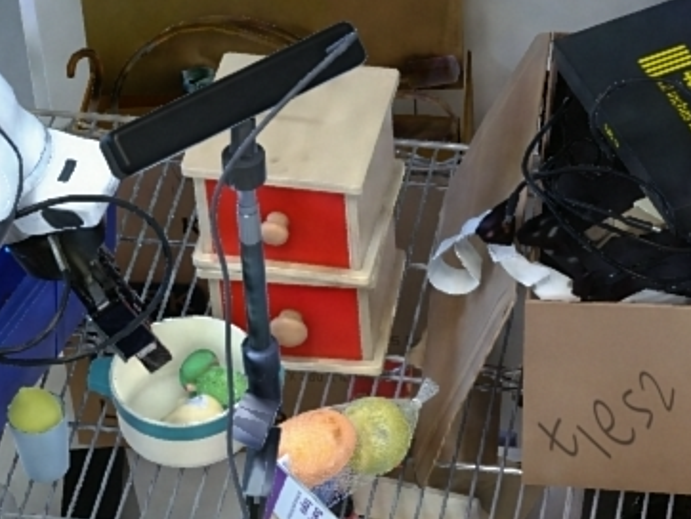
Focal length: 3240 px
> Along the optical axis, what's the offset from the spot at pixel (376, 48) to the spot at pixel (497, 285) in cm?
approx. -106 cm
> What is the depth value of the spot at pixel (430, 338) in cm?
approx. 274 cm
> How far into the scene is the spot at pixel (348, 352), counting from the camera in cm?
approx. 273 cm
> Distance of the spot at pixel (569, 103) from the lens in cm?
approx. 263 cm
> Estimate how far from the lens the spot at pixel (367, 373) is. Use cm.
approx. 273 cm
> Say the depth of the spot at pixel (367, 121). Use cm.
approx. 263 cm
